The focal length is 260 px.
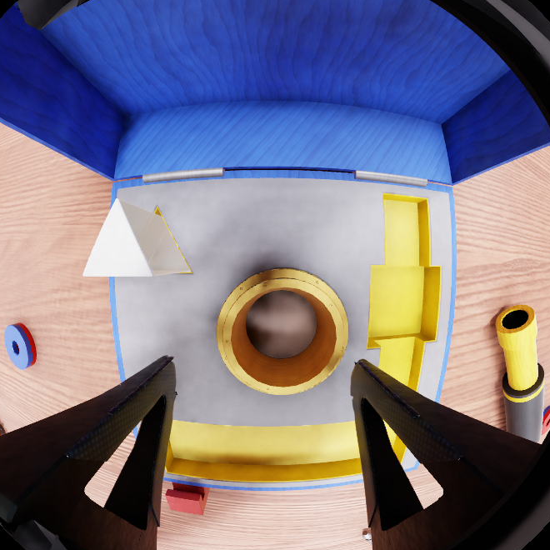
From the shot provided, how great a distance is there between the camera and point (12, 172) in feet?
0.42

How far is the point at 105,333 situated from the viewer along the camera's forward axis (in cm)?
13.8

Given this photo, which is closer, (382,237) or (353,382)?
(353,382)

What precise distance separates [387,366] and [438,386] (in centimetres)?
3.5

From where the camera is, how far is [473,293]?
142 millimetres

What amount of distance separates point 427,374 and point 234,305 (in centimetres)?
10.9

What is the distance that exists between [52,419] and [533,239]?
301mm

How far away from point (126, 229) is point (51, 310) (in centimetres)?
13.6

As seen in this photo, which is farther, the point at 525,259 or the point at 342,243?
the point at 525,259

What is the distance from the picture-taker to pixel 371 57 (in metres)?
0.07

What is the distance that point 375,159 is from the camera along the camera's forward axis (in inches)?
4.19

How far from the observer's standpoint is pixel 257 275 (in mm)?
106

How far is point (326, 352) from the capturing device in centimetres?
10.8

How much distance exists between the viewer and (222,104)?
0.340ft

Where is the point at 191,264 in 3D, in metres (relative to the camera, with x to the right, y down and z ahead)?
(-0.037, -0.005, 0.110)

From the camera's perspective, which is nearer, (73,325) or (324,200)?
(324,200)

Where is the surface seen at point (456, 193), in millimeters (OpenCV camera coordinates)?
(123, -54, 138)
